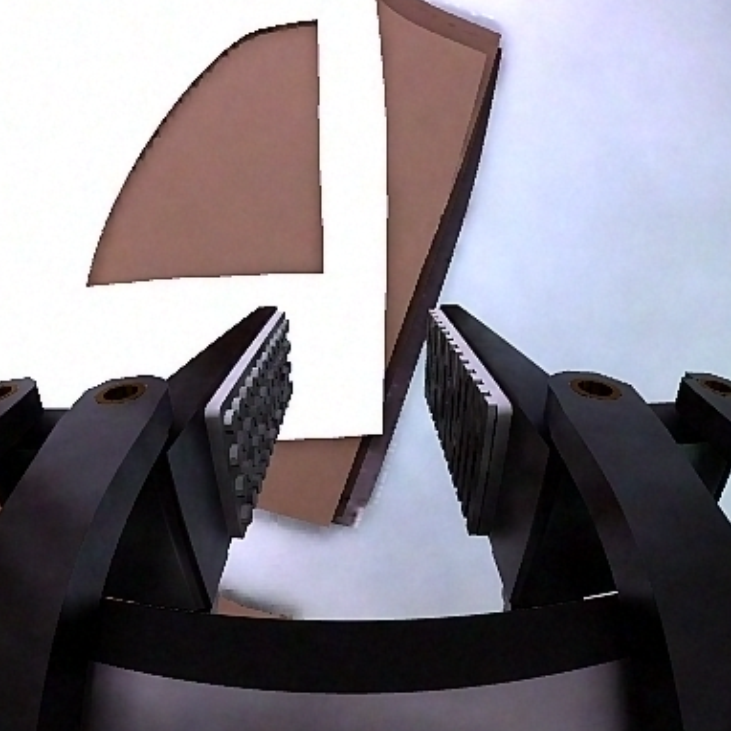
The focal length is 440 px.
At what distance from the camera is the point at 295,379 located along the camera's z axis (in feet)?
0.73

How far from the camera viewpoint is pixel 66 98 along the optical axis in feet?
0.60

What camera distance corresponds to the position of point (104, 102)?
0.607 feet

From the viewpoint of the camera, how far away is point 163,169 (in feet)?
0.65

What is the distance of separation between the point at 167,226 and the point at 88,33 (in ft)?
0.47

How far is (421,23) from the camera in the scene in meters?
0.19

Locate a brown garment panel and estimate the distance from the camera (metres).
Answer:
[245, 146], 0.198 metres

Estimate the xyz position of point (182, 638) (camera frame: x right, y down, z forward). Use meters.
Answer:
(-0.011, 0.016, 0.021)

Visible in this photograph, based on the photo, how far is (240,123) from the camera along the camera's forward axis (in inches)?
7.69

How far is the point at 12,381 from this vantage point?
0.05 meters

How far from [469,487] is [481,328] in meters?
0.03

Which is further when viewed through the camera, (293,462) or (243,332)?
(293,462)

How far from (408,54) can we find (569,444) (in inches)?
8.94

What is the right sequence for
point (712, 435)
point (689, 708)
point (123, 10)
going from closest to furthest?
point (689, 708) → point (712, 435) → point (123, 10)

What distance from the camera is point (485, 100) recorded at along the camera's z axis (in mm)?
202

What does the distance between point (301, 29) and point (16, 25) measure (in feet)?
0.66

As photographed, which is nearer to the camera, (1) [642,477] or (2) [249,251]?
(1) [642,477]

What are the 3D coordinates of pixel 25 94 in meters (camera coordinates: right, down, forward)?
(-0.205, -0.168, 0.178)

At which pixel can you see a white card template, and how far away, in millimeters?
(52,163), 191 millimeters
